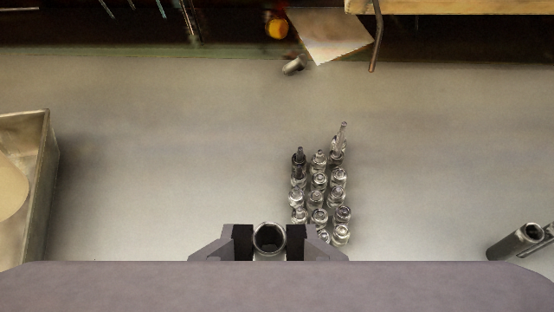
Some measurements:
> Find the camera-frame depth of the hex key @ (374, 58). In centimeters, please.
Approx. 33 cm
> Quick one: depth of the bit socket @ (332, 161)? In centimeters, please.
Approx. 37 cm
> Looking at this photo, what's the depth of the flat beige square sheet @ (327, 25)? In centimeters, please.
Approx. 47 cm
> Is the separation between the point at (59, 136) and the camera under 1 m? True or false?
True
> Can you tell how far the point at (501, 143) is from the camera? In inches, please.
Approx. 16 in
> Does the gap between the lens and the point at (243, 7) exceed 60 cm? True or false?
False
